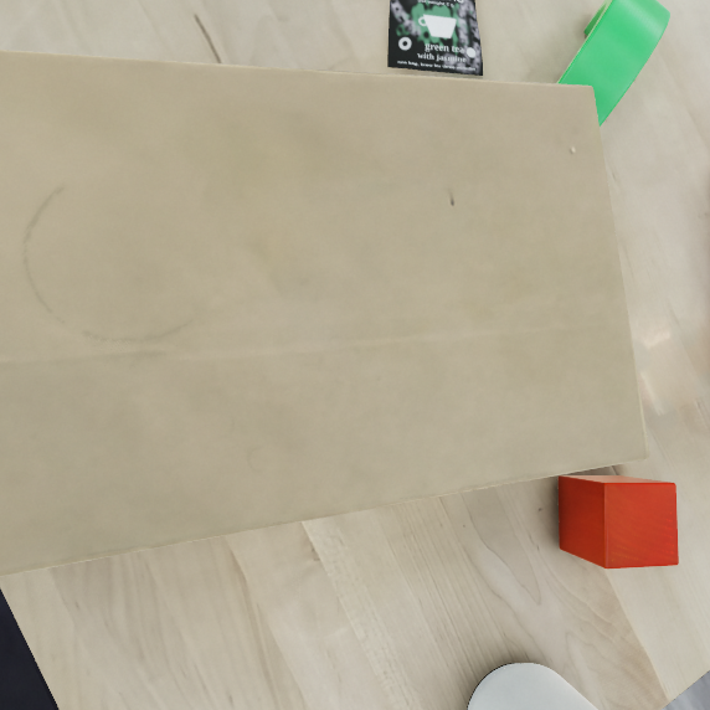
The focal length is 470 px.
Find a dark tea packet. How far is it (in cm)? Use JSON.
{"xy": [443, 26], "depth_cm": 34.3}
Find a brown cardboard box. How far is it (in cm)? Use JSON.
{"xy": [220, 237], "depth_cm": 20.2}
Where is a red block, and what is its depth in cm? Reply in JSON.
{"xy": [626, 521], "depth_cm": 28.0}
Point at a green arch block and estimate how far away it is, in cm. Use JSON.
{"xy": [622, 17], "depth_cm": 29.8}
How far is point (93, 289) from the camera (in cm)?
18.8
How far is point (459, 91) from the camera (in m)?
0.236
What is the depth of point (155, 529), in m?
0.186
